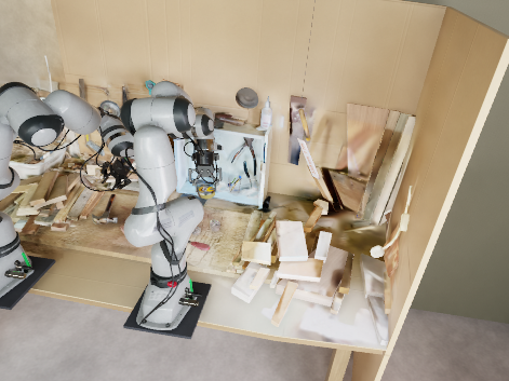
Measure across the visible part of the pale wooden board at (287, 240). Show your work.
Actual span ≈ 12.2 cm
Opposite edges: (276, 242), (304, 239)
Apparent span = sqrt((304 - 276)^2 + (242 - 239)^2) = 28 px
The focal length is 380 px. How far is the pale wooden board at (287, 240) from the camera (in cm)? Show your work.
Depth = focal length * actual span / apparent span = 380 * 12.2 / 28 = 165.6 cm
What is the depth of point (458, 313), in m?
2.458
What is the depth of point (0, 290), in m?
1.279
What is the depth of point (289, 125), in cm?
188.7
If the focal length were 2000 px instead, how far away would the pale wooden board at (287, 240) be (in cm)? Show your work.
Depth = focal length * actual span / apparent span = 2000 * 12.2 / 28 = 871.4 cm
